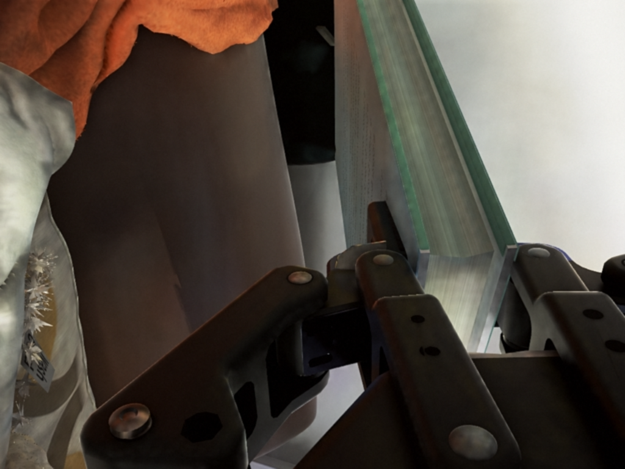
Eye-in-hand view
The camera is separated from the white pillow seen at (31, 152) by 0.199 metres.
The scene depth at the point at (42, 263) is 0.223 metres.
The point at (374, 83) is located 0.046 metres from the end effector's fingertips.
From the hand's current position, the white pillow seen at (31, 152) is to the left.
Seen from the wrist camera, the point at (42, 263) is offset from the fingertips by 0.139 metres to the left.
